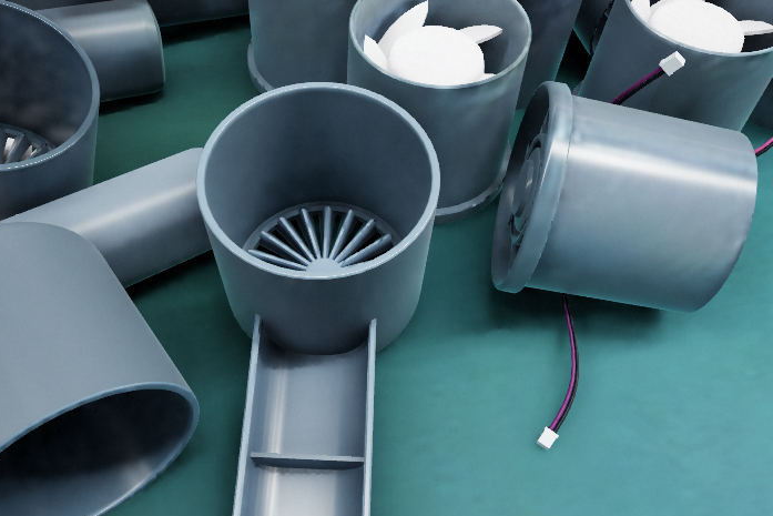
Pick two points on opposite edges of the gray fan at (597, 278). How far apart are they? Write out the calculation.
Real size ≈ 6.4 cm
Edge pixels: (492, 249), (702, 307)
Size in the image = √((702 − 492)² + (307 − 249)²) = 218 px
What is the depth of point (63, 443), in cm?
20.0
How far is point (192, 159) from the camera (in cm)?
21.5
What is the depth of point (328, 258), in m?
0.229
